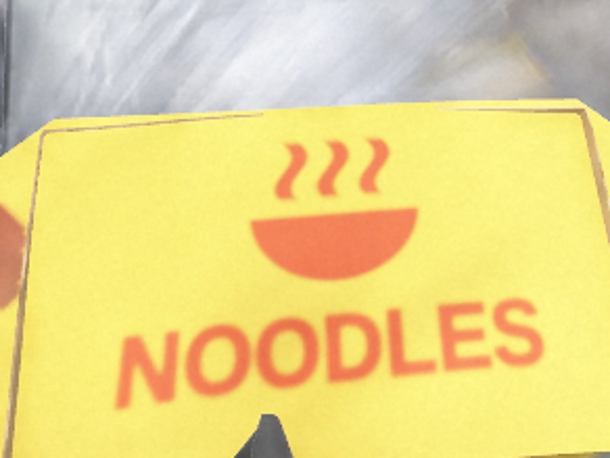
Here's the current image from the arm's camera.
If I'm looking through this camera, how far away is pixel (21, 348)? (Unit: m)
0.163 meters
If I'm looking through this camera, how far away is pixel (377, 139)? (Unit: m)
0.186 meters
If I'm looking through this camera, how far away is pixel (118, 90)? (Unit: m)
0.249 meters
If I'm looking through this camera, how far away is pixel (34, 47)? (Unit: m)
0.252 meters
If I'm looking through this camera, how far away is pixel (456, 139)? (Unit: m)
0.188 meters
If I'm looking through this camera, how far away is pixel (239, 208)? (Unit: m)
0.178 meters
